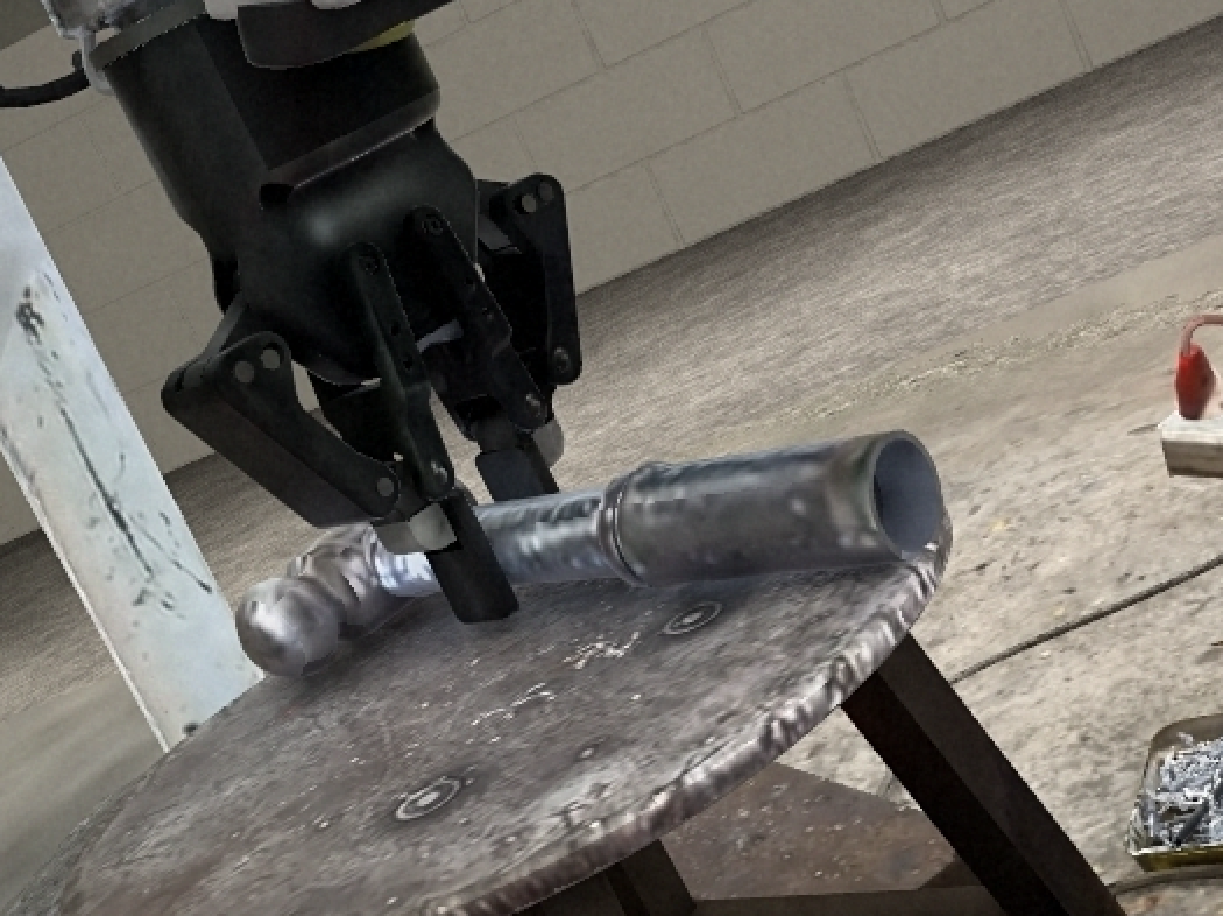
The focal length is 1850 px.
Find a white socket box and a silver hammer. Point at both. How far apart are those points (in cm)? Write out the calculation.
White socket box: at (1205, 406), depth ≈ 102.7 cm
Silver hammer: at (653, 525), depth ≈ 44.4 cm
Offset across the image ≈ 32.9 cm
Depth offset = 102.7 - 44.4 = 58.3 cm
Straight-line distance = √(offset across the image² + depth offset²) = √(32.9² + 58.3²) = 66.9 cm
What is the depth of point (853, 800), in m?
0.834
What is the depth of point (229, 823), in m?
0.449
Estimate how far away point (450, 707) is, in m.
0.456
